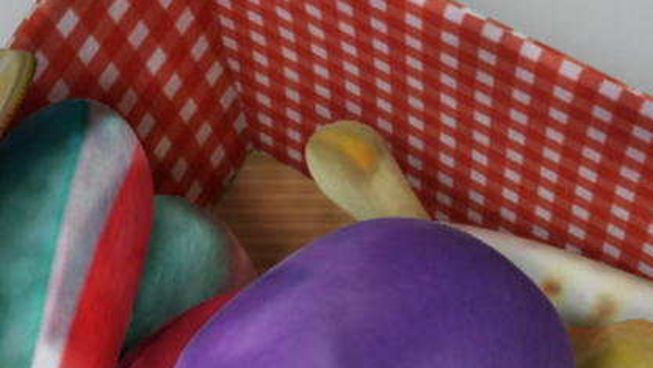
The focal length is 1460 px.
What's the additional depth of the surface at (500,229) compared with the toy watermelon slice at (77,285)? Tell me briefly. Around 6.5 cm, I think.
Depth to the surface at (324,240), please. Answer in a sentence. The surface at (324,240) sits about 26.0 cm away.
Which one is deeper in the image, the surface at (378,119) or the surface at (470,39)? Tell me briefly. the surface at (378,119)
